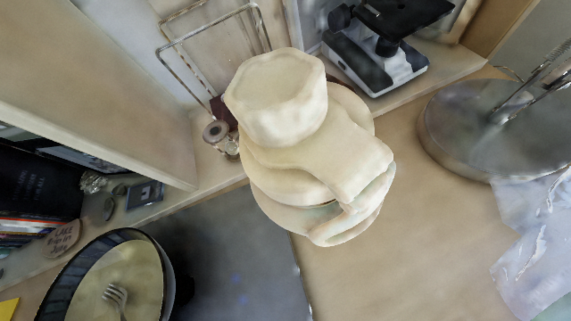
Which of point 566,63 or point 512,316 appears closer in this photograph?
point 566,63

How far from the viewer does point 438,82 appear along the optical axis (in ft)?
1.061

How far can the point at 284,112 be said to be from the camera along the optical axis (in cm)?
6.4

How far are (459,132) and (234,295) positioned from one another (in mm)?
404

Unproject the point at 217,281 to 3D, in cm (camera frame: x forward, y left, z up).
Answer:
(26.8, 10.2, -18.0)

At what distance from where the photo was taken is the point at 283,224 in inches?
4.25

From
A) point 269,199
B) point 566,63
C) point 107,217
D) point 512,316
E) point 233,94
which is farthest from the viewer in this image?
point 107,217

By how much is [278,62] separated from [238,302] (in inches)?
11.89

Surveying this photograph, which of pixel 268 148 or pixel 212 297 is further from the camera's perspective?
pixel 212 297

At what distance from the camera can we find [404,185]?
0.281 meters

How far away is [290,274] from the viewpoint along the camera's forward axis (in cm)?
25.0

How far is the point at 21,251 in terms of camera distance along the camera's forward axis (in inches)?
14.92

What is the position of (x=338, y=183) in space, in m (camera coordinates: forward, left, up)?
(0.067, -0.020, -0.008)

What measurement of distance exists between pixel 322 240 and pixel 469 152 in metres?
0.290

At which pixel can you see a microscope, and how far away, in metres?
(373, 61), 0.332 metres

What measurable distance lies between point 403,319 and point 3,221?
653 millimetres

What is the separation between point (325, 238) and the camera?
88 mm

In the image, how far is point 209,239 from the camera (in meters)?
0.298

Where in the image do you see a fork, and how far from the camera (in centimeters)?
(123, 318), 23.0 centimeters
